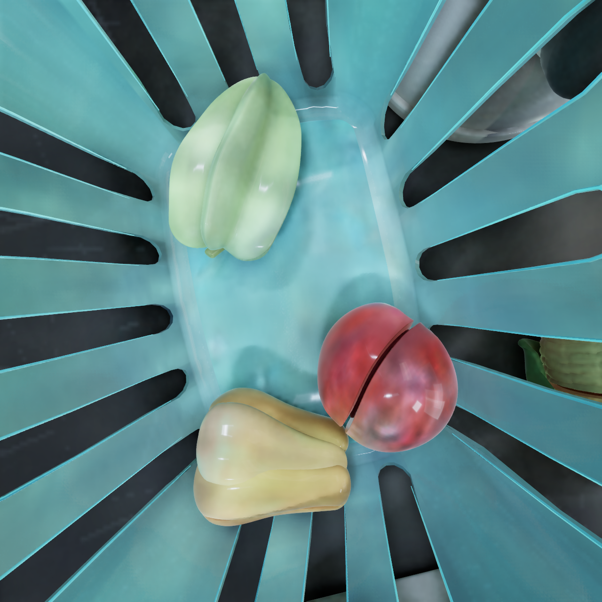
> What's the distance to the light green produce @ (220, 189) from the camera position?
About 8.6 cm from the camera.
> Please determine how far apart the light green produce @ (220, 189) and the red round fruit @ (399, 374) are.
Looks like 8.3 cm.
> What's the distance to the pale yellow bell pepper @ (248, 439) from the camera position?
Close to 9.2 cm.
> depth check: the red round fruit @ (399, 374) vs the spot at (466, 163), which is farther
Farther: the spot at (466, 163)
> Which has more distance from the camera: the spot at (85, 400) or the spot at (159, 423)?
It's the spot at (159, 423).
> Compute the norm of the vector from the pale yellow bell pepper @ (248, 439) to the spot at (64, 140).
About 13.0 cm.
> The spot at (133, 130) — depth?
Close to 11.4 cm.
